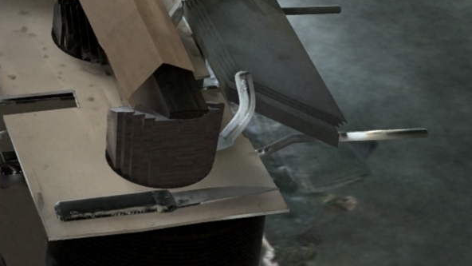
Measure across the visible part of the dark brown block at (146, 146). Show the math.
Actual size ≈ 9.8 cm
Opposite edges: (106, 148), (217, 144)
Apparent size = √((217 - 106)² + (148 - 144)²) = 111 px
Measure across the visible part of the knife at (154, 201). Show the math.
Actual size ≈ 18.3 cm
Opposite edges: (54, 211), (267, 192)
Apparent size = √((267 - 54)² + (211 - 192)²) = 214 px
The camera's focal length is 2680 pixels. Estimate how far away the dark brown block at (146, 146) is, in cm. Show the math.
Depth = focal length × actual size / apparent size = 2680 × 9.8 / 111 = 236.6 cm
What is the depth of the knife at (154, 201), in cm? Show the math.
Depth = focal length × actual size / apparent size = 2680 × 18.3 / 214 = 229.2 cm
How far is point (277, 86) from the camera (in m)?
2.342
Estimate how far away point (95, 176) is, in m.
2.275
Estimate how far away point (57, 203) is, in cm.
222.5
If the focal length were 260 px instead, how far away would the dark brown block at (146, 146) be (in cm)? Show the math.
Depth = focal length × actual size / apparent size = 260 × 9.8 / 111 = 23.0 cm
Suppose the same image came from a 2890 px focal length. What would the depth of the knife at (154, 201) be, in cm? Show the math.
Depth = focal length × actual size / apparent size = 2890 × 18.3 / 214 = 247.1 cm
